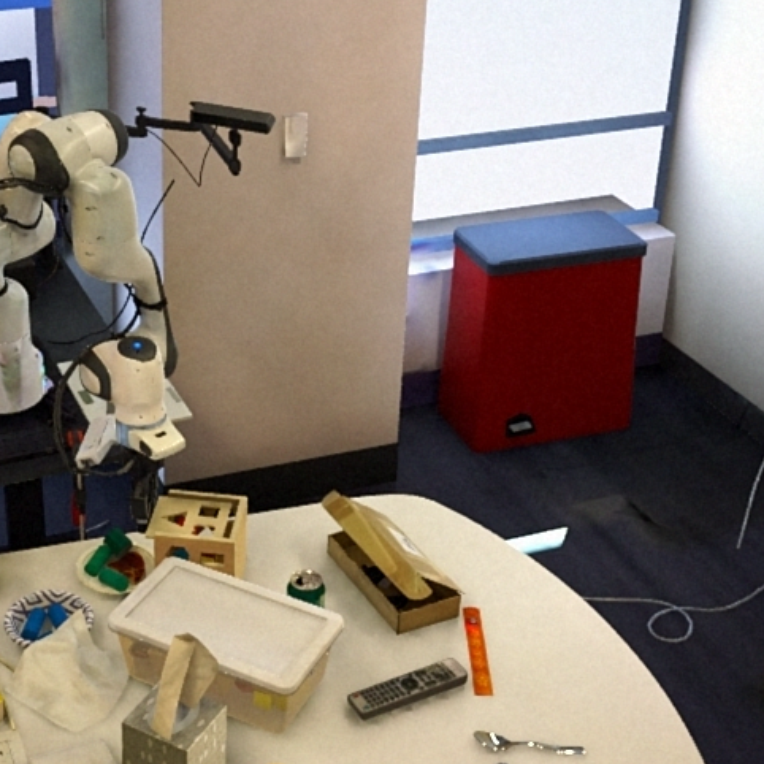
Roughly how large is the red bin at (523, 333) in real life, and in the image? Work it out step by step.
Real size ≈ 69.4 cm
Edges: (531, 443), (552, 215)
Size in pixels = √((552 - 531)² + (443 - 215)²) = 229 px
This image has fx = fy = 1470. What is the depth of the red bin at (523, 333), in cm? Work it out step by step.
Distance = focal length × real size / size in pixels = 1470 × 69.4 / 229 = 445.5 cm
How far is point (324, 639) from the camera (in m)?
2.28
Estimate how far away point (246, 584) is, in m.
2.41
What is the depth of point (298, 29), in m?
3.61
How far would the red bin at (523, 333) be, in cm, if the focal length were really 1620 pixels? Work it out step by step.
Distance = focal length × real size / size in pixels = 1620 × 69.4 / 229 = 491.0 cm
